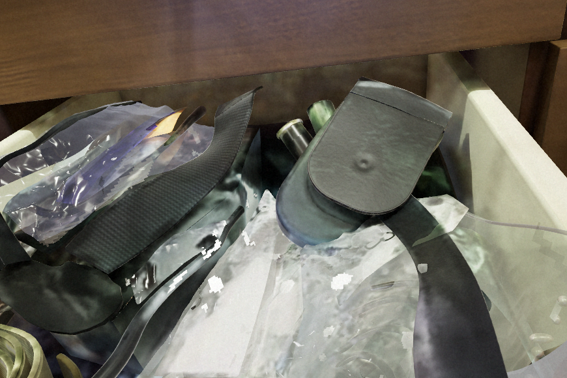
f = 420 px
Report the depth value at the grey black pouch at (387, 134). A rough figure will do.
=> around 8 inches
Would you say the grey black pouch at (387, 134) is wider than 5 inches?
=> no
